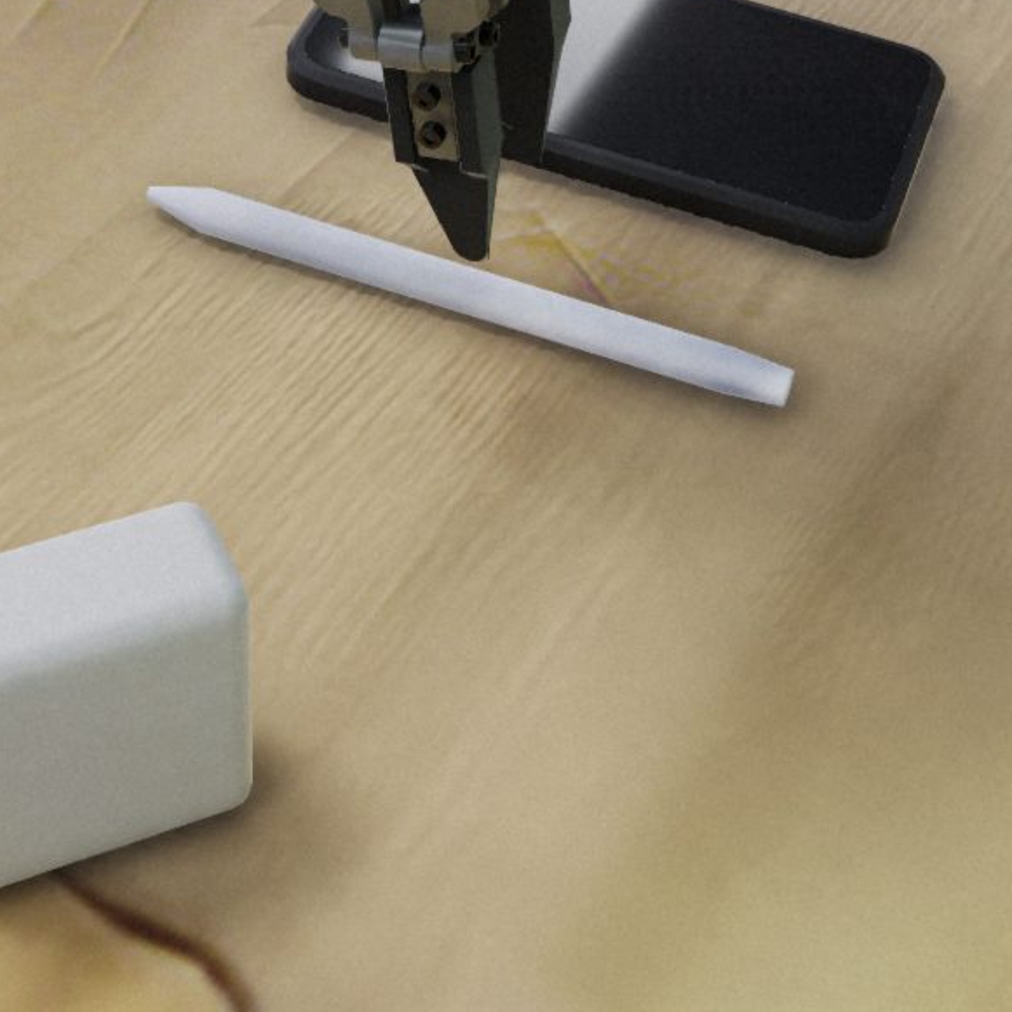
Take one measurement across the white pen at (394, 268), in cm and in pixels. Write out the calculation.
Physical size: about 16.3 cm
Edges: (146, 192), (790, 389)
Size in pixels = sqrt((790 - 146)^2 + (389 - 192)^2) = 673 px
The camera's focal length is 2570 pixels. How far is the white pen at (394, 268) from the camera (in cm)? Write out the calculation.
Depth = focal length * physical size / size in pixels = 2570 * 16.3 / 673 = 62.2 cm
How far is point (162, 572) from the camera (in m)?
0.464
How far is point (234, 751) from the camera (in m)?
0.491
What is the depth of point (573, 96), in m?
0.658
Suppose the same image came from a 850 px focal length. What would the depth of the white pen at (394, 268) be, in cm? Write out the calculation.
Depth = focal length * physical size / size in pixels = 850 * 16.3 / 673 = 20.6 cm
